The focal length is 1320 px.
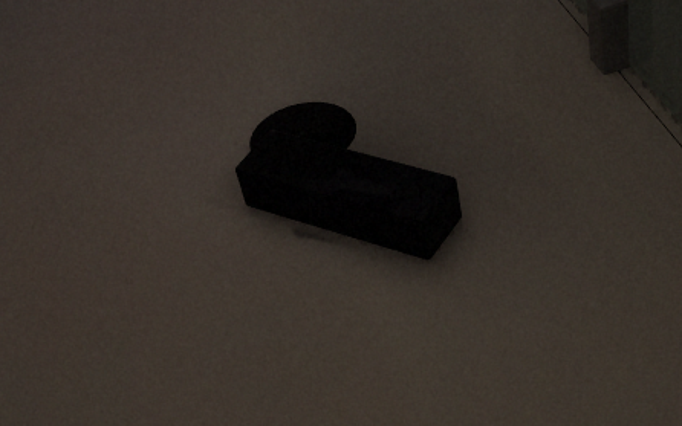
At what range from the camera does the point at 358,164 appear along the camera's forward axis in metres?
0.73

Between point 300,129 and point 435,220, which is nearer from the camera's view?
point 435,220

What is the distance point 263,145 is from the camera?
76.3 centimetres

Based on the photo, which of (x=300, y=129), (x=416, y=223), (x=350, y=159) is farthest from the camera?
(x=300, y=129)

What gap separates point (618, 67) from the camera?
0.80 metres

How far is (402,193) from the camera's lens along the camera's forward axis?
71.0cm

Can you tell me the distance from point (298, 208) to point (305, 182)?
19 millimetres

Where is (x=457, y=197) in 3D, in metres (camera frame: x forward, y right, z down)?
(0.720, 0.064, -0.008)

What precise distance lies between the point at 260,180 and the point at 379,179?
71 mm

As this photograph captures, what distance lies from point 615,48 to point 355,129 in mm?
165

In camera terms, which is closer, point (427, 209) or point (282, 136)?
point (427, 209)

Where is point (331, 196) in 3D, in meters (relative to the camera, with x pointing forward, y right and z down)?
(0.721, -0.005, -0.009)

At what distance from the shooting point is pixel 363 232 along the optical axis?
2.381 feet

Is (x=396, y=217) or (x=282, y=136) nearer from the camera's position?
(x=396, y=217)

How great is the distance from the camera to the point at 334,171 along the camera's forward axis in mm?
734

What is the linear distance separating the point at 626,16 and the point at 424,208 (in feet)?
0.61

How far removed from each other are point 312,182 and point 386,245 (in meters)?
0.05

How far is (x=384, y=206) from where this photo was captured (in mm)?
705

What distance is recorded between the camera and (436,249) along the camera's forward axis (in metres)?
0.71

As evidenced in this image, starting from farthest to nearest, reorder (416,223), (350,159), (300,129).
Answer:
1. (300,129)
2. (350,159)
3. (416,223)

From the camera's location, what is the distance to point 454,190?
2.343 ft

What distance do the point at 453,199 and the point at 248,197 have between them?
0.12m

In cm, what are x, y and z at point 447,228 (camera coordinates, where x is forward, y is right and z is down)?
(71.8, 5.8, 0.8)
